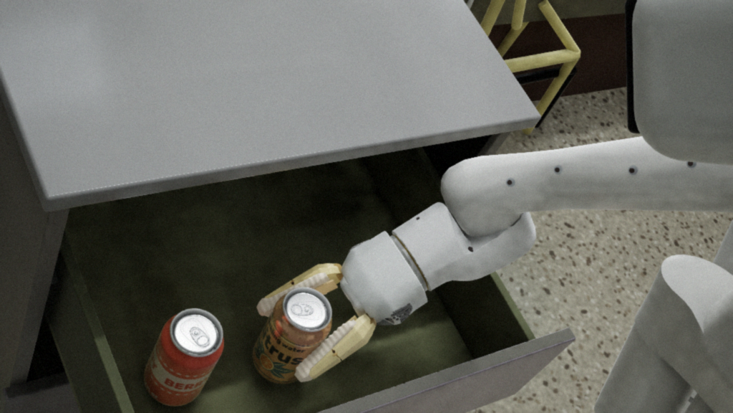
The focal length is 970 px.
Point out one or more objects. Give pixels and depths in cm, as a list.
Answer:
- red drink can [165, 373]: 98.9 cm
- orange can [308, 315]: 102.2 cm

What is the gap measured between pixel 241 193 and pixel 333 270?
24.5 cm

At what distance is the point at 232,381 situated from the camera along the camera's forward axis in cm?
109.2

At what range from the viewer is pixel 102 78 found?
3.031 ft

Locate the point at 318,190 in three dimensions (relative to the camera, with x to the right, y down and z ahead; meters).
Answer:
(-0.065, -0.022, 1.306)

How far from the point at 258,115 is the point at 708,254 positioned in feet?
5.985

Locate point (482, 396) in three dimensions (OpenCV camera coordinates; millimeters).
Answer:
(141, 231, 1181)

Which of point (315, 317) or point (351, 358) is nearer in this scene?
point (315, 317)

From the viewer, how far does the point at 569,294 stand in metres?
2.222

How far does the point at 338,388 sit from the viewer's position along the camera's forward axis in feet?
3.733

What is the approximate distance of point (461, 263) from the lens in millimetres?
1053

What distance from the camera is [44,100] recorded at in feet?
2.898

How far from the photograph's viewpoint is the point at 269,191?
1.273 m

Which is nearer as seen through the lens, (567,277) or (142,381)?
(142,381)

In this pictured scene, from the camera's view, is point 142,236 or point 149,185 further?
point 142,236

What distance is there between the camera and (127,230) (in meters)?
1.156

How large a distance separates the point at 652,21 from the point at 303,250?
80.4cm

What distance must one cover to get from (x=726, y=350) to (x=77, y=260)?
0.772m
